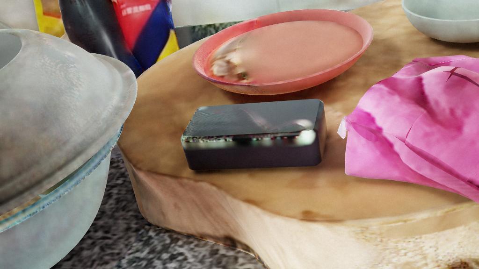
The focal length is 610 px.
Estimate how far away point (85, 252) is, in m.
0.551
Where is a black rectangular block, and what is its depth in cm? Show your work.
Location: (241, 136)
Opposite edges: (181, 141), (327, 131)
Size in pixels = √((327 - 181)² + (141 - 131)²) = 146 px
Physical size ≈ 11.3 cm
Depth = focal length · physical size / size in pixels = 610 · 11.3 / 146 = 47.2 cm
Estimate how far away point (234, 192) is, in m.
0.457
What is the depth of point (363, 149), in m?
0.424
